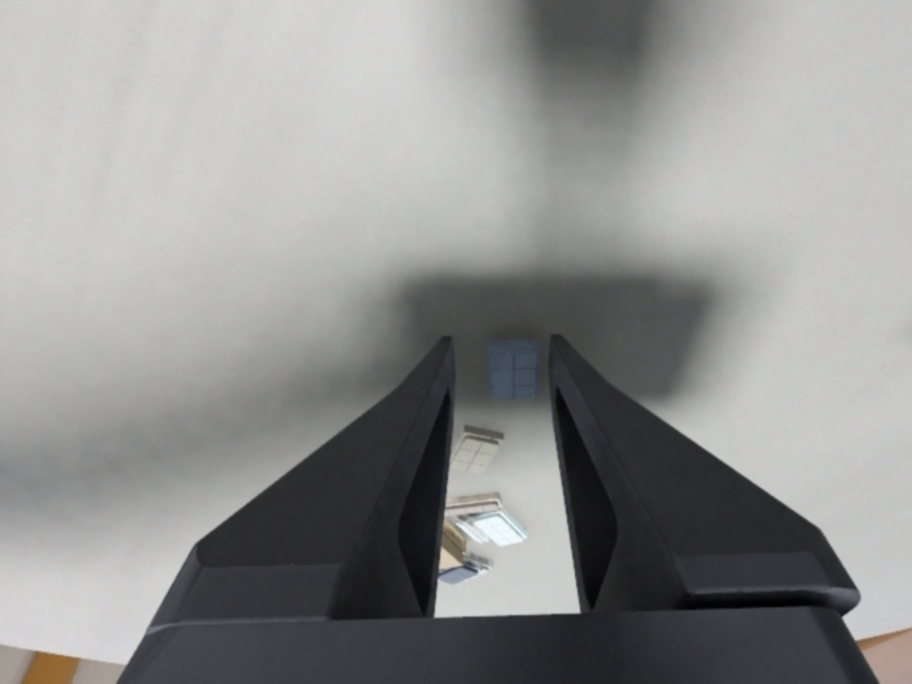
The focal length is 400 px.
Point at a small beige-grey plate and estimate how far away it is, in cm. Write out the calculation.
Location: (477, 454)
Edges: (453, 445), (494, 454)
Size in pixels = sqrt((494 - 453)**2 + (454 - 445)**2) = 42 px
Physical size ~ 1.6 cm
Depth = focal length * physical size / size in pixels = 400 * 1.6 / 42 = 15.2 cm
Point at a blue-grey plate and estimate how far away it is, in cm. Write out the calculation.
Location: (510, 360)
Edges: (489, 369), (537, 369)
Size in pixels = 537 - 489 = 48 px
Physical size ~ 1.5 cm
Depth = focal length * physical size / size in pixels = 400 * 1.5 / 48 = 12.5 cm
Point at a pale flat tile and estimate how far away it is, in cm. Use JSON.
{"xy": [492, 520], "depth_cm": 18.6}
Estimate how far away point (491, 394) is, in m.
0.136
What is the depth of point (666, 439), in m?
0.063
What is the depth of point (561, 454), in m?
0.103
